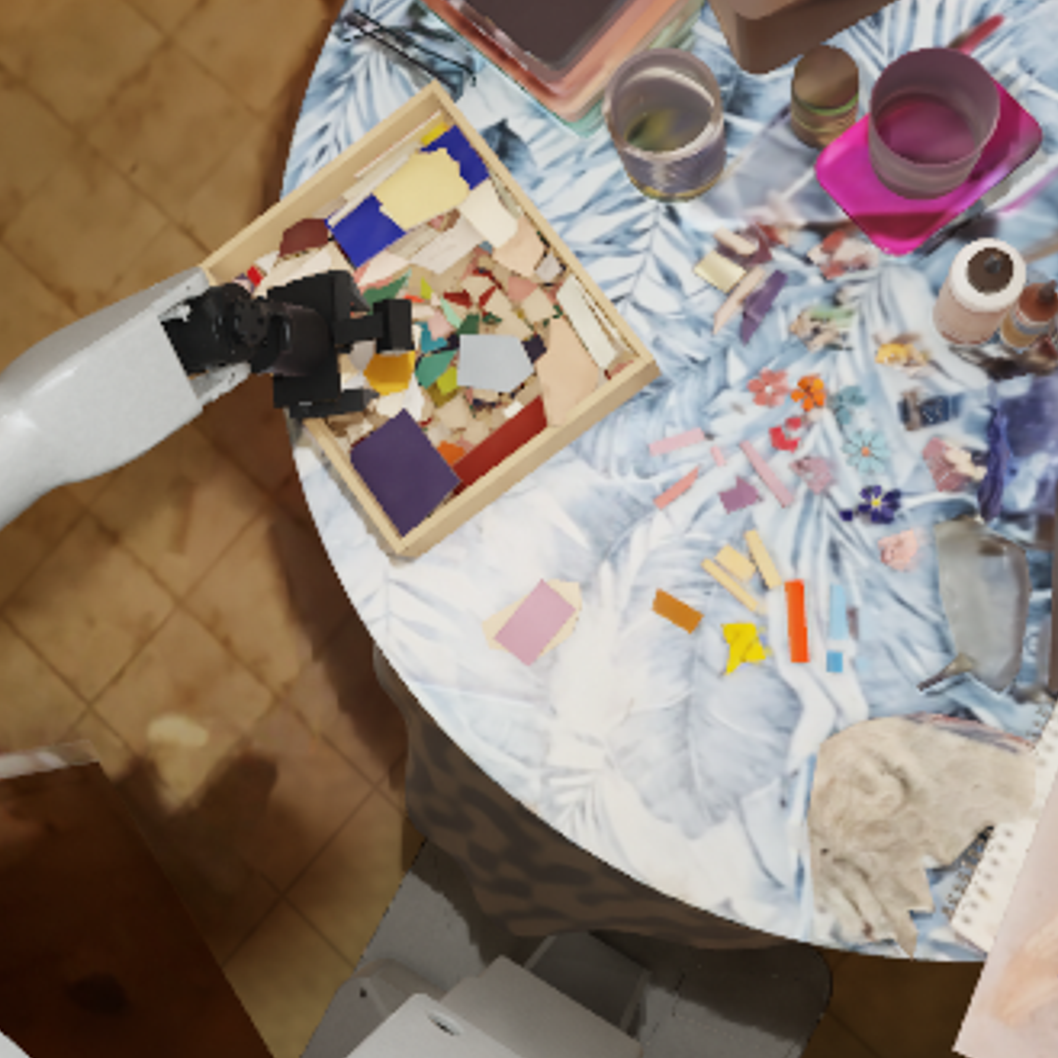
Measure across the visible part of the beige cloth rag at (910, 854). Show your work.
Real size ≈ 19.2 cm
Endpoints: (894, 942), (937, 714)
Apparent size = sqrt((937 - 894)^2 + (942 - 714)^2) = 232 px
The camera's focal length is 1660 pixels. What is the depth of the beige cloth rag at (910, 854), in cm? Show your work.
Distance from the camera = focal length * real size / apparent size = 1660 * 19.2 / 232 = 137.4 cm
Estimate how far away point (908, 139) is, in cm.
143.4
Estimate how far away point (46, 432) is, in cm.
117.7
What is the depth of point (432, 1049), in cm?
108.8
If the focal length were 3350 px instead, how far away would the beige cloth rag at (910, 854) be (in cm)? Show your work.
Distance from the camera = focal length * real size / apparent size = 3350 * 19.2 / 232 = 277.2 cm
